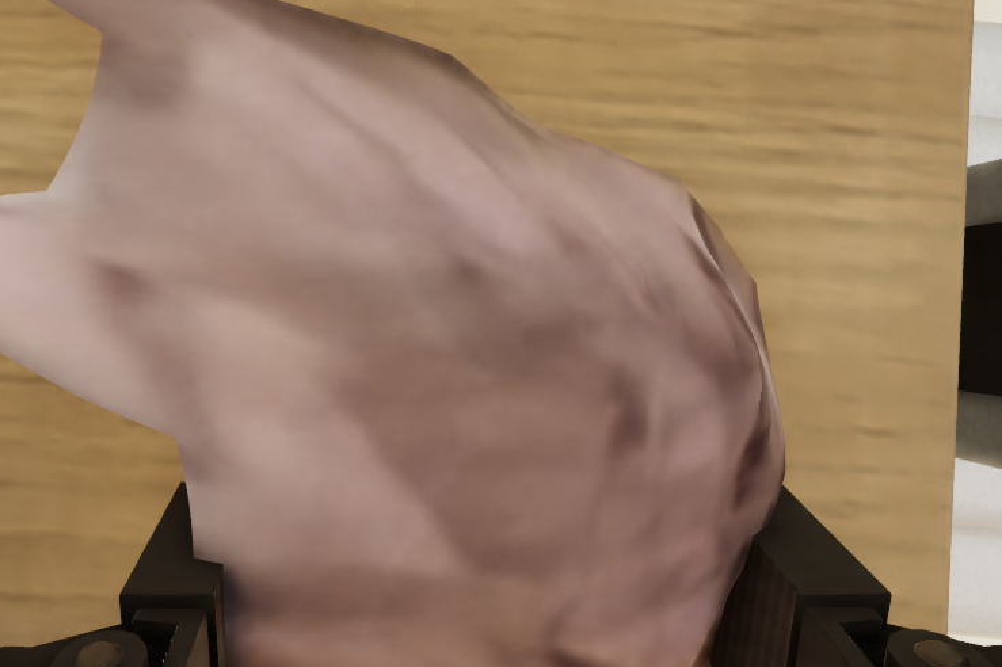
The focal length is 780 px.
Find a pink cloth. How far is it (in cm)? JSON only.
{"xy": [370, 225], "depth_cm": 5.7}
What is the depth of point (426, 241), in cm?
5.7
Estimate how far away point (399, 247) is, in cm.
5.7
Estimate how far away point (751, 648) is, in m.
0.073
